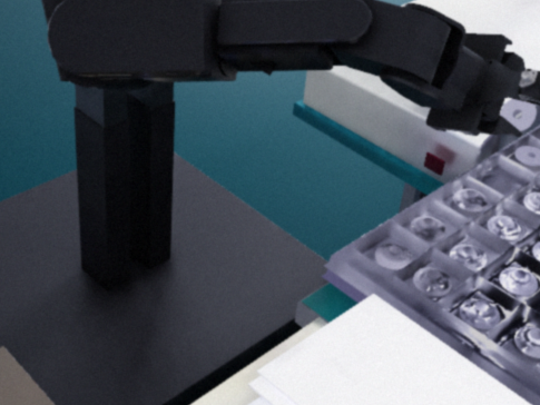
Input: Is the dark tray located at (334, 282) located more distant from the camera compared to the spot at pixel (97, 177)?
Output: Nope.
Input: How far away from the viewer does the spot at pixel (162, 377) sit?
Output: 151 cm.
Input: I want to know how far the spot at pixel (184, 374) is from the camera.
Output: 152 cm.
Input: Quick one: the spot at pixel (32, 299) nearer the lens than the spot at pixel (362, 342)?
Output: Nope.
